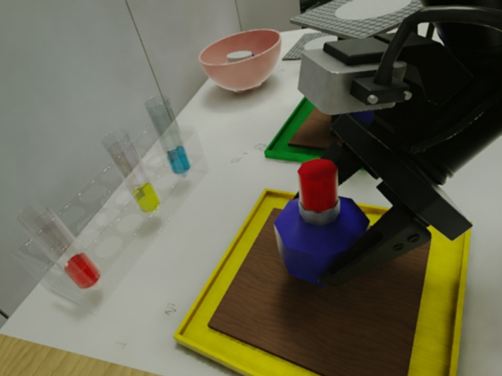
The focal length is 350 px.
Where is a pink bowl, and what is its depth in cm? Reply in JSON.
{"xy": [254, 72], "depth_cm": 56.9}
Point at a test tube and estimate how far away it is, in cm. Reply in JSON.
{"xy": [121, 142], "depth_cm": 35.1}
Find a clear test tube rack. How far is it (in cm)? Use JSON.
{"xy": [130, 240], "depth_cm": 37.1}
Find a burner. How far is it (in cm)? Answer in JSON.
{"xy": [300, 230], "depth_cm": 24.8}
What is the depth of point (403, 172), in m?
0.20
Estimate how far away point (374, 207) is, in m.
0.34
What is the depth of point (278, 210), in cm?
37.6
